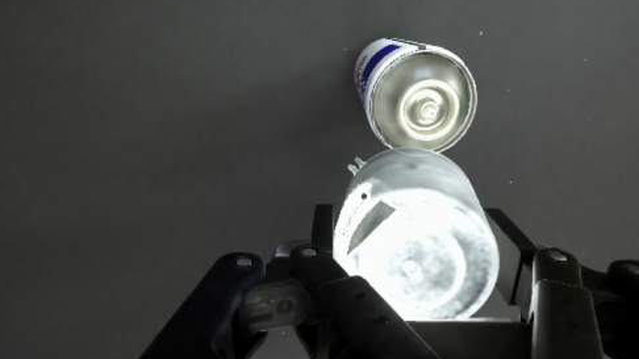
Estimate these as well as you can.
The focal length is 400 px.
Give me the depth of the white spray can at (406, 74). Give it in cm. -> about 20.6 cm
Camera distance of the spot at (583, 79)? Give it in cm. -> about 36.9 cm
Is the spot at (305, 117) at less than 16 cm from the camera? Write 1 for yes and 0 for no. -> 0
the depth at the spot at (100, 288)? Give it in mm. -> about 471 mm
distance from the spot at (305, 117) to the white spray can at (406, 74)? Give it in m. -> about 0.195 m
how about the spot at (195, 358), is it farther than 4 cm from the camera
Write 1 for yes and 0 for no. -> 1
